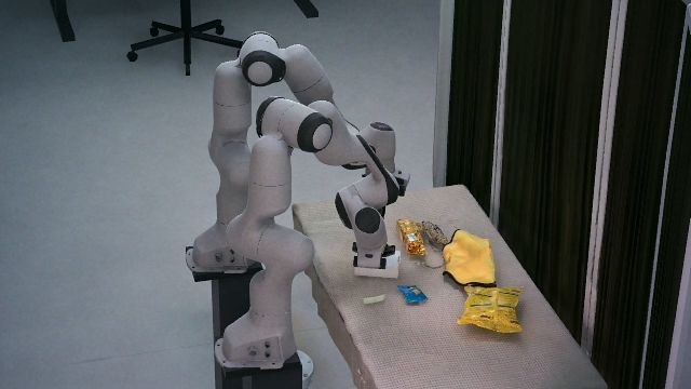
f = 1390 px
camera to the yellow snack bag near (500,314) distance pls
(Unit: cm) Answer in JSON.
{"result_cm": 390}
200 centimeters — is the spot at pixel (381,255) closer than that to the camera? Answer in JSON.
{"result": false}
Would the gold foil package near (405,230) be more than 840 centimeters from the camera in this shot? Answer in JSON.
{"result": false}
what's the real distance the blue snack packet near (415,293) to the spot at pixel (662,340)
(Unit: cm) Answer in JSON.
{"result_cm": 84}
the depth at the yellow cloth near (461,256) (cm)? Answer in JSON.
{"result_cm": 422}
